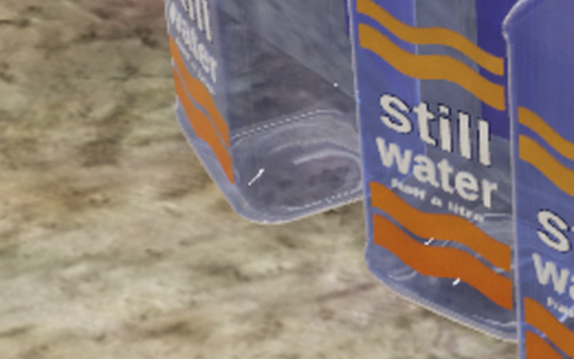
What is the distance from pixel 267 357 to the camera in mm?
758

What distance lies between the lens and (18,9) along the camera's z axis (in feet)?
2.95

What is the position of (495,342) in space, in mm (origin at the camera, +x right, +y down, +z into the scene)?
(56, 44, 756)

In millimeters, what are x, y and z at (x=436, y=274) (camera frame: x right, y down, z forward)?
(40, 25, 749)

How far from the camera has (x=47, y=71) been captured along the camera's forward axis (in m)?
0.87

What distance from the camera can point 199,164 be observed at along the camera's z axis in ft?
2.72

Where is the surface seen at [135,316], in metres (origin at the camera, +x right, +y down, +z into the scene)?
(-0.042, 0.037, 0.776)

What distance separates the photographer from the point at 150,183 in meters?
0.82

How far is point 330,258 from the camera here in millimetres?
789

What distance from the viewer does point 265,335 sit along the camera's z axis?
30.14 inches

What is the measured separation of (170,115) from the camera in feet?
2.78

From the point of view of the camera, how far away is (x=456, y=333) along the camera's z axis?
76.0cm
